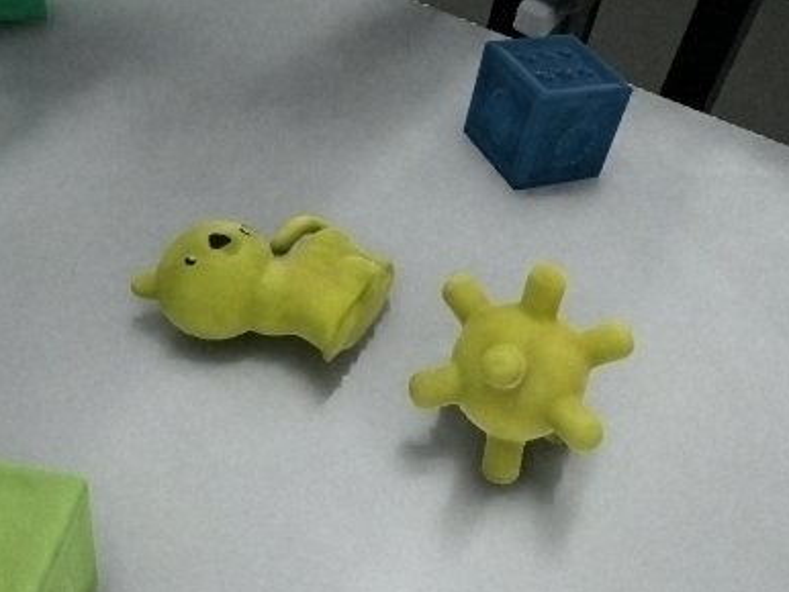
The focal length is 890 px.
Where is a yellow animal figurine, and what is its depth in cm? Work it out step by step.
Pixel: (209, 268)
Edge pixels: (159, 259), (383, 300)
Span in the image = sqrt((383 - 159)**2 + (300 - 259)**2) = 228 px
Actual span ~ 8.5 cm
Depth = focal length * actual span / span in the image = 890 * 8.5 / 228 = 33.2 cm
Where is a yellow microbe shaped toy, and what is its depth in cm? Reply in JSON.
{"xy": [495, 356], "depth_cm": 27.2}
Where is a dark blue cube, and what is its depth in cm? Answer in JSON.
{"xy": [569, 119], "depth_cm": 42.7}
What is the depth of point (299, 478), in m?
0.299
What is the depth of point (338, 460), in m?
0.308
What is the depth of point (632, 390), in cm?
35.7
